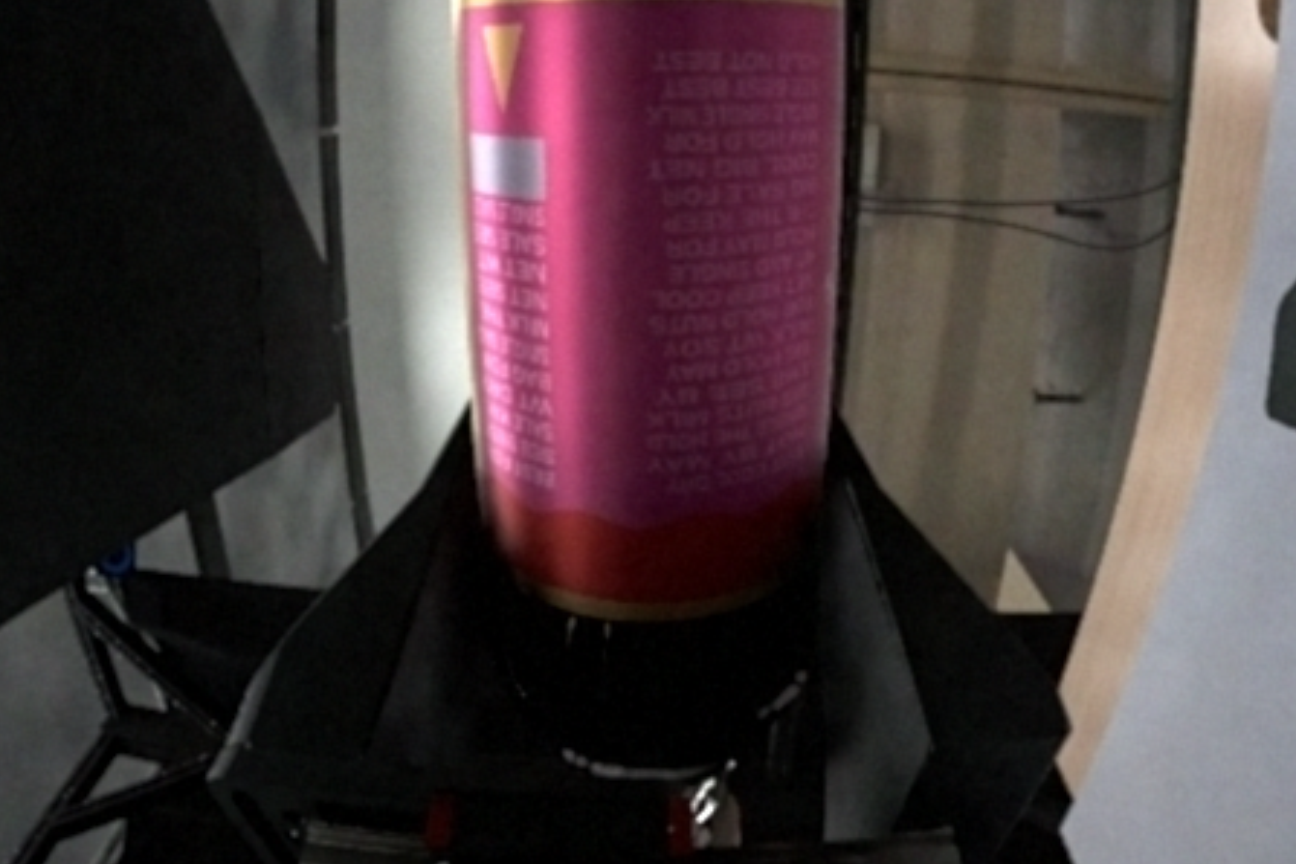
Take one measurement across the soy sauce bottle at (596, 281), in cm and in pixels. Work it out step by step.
Physical span ≈ 5.5 cm
Endpoints: (464, 281), (835, 281)
Span in pixels = 835 − 464 = 371 px
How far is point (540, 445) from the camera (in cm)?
12.6
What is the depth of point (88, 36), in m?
0.036
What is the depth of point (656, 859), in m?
0.087
